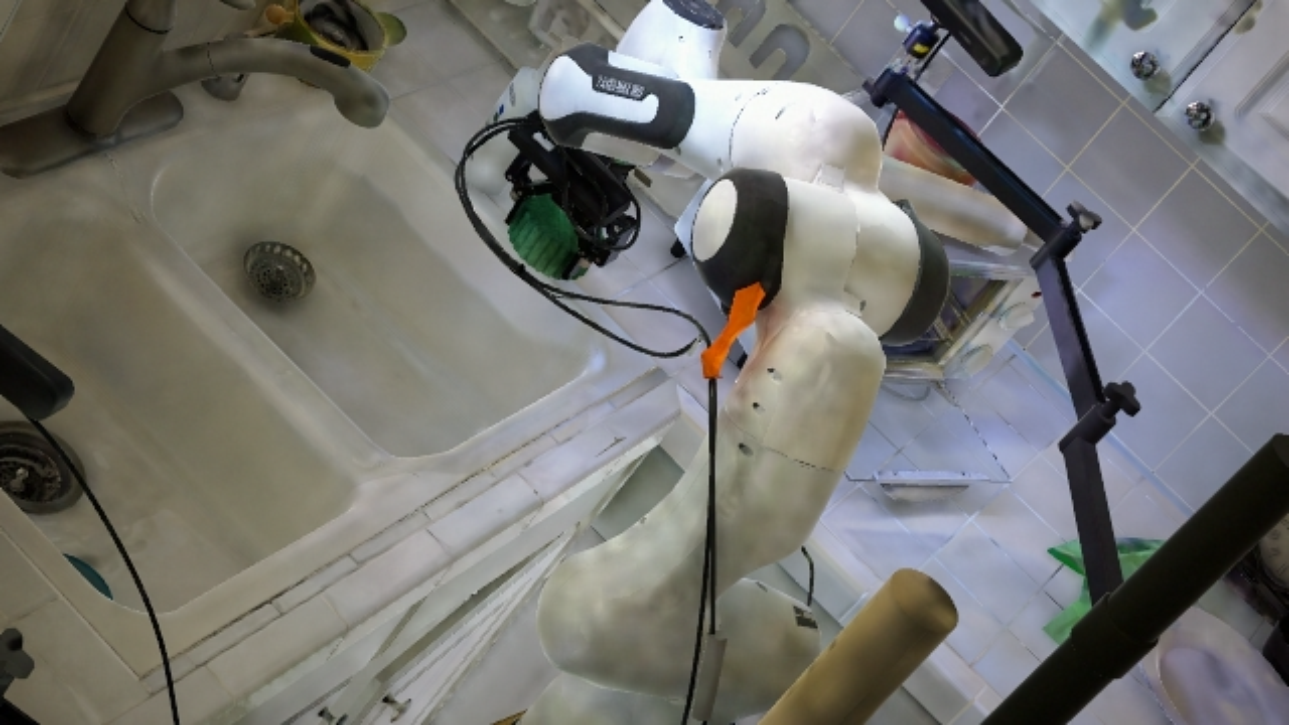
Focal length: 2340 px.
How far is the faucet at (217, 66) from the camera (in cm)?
223.4
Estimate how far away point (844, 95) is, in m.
2.940
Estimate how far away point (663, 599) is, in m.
1.819
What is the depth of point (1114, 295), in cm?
290.5
